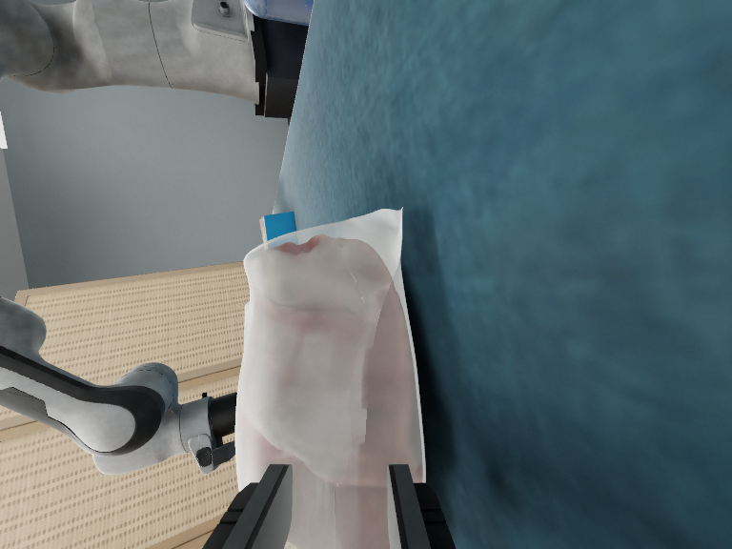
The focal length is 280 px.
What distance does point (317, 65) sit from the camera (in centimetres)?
19.8

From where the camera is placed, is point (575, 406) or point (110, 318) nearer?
point (575, 406)

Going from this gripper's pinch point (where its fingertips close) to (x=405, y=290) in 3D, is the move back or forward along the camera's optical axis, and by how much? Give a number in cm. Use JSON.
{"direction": "forward", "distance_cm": 4.3}

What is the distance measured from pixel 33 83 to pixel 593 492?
0.761 metres

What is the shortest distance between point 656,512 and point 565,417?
0.019m

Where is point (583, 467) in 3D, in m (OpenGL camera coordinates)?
(0.051, -0.045, -0.064)

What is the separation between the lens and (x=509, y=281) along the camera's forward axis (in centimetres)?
7.5

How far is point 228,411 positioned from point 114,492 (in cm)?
80.1

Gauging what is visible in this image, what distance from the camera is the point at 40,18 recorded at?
39.1cm

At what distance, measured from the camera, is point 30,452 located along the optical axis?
88.7cm

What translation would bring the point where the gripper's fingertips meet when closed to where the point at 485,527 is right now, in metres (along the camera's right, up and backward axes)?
(0.053, -0.020, -0.015)

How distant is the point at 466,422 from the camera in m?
0.103

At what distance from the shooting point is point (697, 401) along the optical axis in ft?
0.148

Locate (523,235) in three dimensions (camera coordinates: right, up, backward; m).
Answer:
(0.039, 0.010, -0.069)

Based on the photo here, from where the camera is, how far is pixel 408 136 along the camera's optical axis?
10.9cm

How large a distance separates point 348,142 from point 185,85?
488 millimetres

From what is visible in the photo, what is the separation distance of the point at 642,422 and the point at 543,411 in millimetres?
22

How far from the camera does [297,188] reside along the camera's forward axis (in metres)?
0.348

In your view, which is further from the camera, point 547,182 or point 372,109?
point 372,109

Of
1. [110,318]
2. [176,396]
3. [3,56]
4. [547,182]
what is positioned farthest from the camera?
[110,318]

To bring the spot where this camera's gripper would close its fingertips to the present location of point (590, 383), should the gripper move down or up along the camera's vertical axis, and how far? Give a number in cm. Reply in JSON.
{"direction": "up", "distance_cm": 5.0}

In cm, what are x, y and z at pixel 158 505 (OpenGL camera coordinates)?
(-68.4, -76.2, -91.5)

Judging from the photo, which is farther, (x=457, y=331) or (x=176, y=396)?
(x=176, y=396)

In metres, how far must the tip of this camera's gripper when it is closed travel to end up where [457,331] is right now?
0.068

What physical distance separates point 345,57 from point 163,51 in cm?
45.8

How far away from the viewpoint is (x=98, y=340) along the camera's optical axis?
1.081 m

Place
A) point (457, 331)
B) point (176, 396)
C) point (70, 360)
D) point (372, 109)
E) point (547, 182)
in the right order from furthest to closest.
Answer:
1. point (70, 360)
2. point (176, 396)
3. point (372, 109)
4. point (457, 331)
5. point (547, 182)
